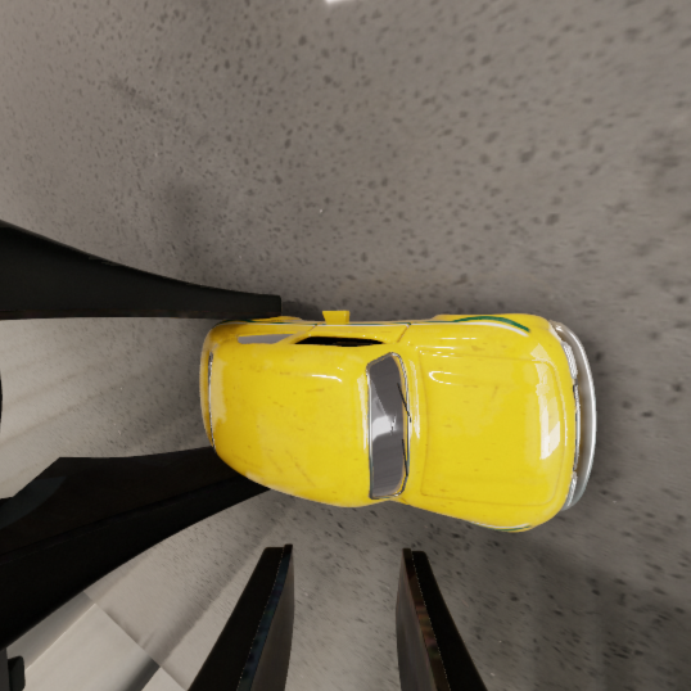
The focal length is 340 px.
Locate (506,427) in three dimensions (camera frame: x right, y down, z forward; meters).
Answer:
(0.030, 0.015, 0.062)

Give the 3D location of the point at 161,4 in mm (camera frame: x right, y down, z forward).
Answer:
(-55, -103, 95)

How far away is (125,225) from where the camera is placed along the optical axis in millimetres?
147

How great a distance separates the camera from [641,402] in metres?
0.076

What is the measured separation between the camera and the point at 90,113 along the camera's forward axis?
5.09 inches

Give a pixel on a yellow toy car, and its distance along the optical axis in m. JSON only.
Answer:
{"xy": [301, 409], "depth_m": 0.067}

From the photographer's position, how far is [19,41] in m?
0.133

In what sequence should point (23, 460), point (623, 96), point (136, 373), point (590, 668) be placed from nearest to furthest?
point (623, 96), point (590, 668), point (136, 373), point (23, 460)

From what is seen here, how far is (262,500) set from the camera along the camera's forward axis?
0.180 meters

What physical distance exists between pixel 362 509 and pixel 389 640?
8.0cm

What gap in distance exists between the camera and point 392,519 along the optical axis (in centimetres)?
13.6

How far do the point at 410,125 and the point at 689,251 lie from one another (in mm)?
63

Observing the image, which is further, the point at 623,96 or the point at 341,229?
the point at 341,229

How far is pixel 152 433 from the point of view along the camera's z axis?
0.707 feet

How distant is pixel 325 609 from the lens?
192mm

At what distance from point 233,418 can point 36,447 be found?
1.392ft

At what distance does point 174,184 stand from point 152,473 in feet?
0.324

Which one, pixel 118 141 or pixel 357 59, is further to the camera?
pixel 118 141
